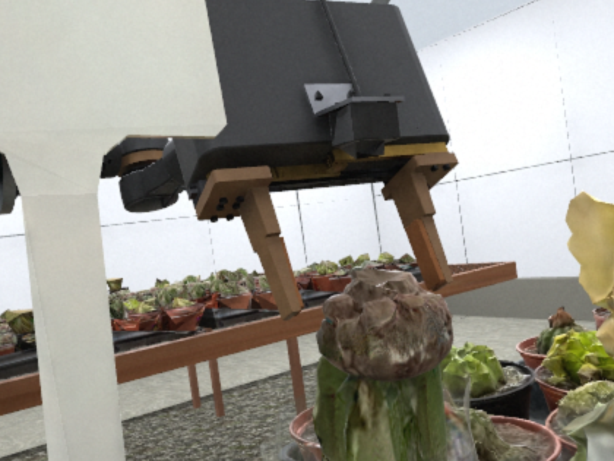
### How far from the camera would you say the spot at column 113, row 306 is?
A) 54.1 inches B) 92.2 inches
A) 54.1 inches

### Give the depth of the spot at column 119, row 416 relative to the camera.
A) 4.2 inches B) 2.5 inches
A) 4.2 inches

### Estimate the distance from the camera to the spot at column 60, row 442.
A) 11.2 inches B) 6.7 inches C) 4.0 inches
C) 4.0 inches

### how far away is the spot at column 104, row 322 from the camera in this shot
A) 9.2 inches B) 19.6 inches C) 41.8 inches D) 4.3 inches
D) 4.3 inches

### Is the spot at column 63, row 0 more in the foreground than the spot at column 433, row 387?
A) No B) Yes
B) Yes

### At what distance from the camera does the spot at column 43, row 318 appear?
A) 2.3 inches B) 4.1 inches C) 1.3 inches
B) 4.1 inches

